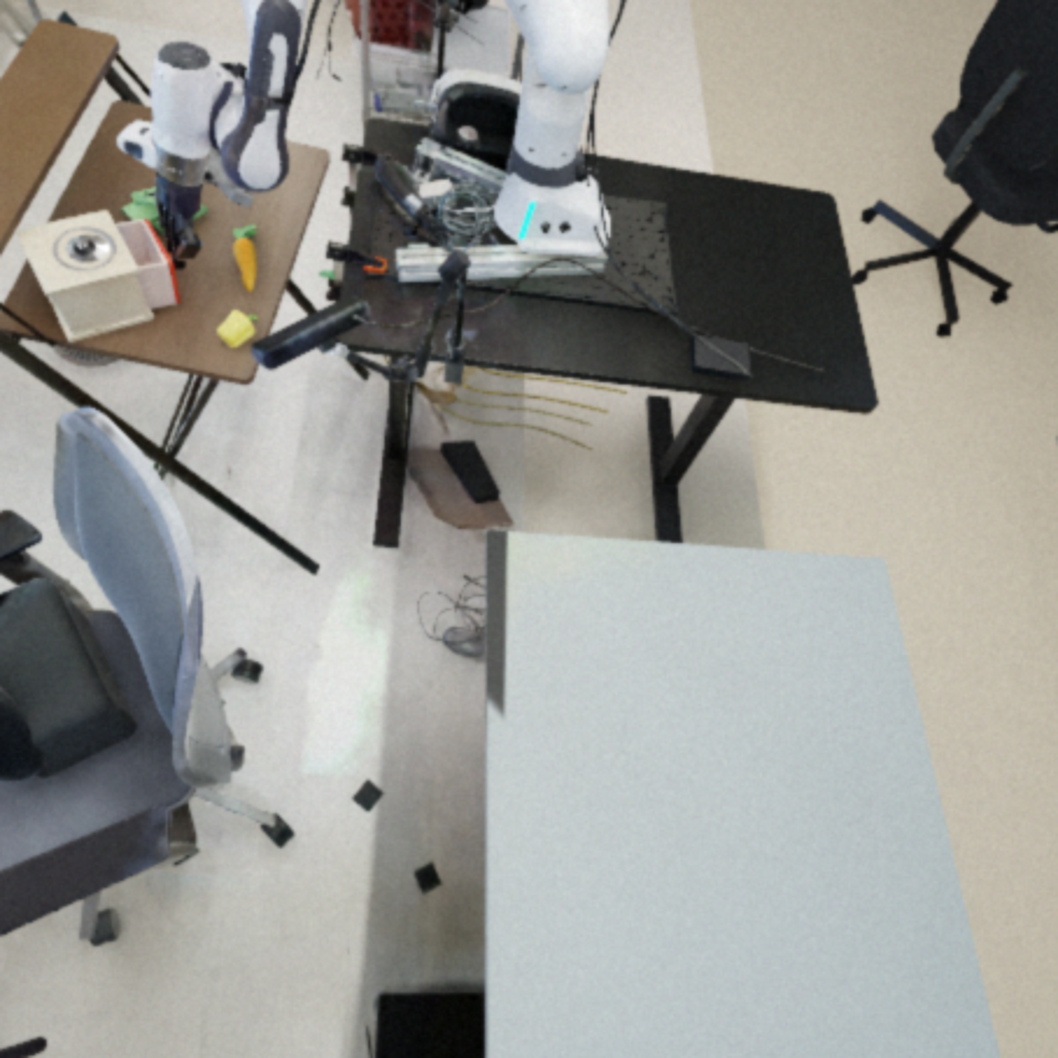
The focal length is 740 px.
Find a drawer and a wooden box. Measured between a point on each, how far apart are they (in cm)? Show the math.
Drawer: at (154, 271), depth ~ 128.1 cm
Wooden box: at (87, 290), depth ~ 123.3 cm
Gap in the image plane ~ 10.5 cm
Depth gap = 128.1 - 123.3 = 4.8 cm
Total distance = sqrt(gap in the image plane**2 + depth gap**2) = sqrt(10.5**2 + 4.8**2) = 11.5 cm
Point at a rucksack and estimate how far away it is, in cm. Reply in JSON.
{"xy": [68, 707], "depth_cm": 114.2}
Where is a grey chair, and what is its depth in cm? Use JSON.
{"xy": [131, 541], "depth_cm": 95.8}
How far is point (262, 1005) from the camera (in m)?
1.574
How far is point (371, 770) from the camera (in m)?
1.799
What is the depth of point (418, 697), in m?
1.886
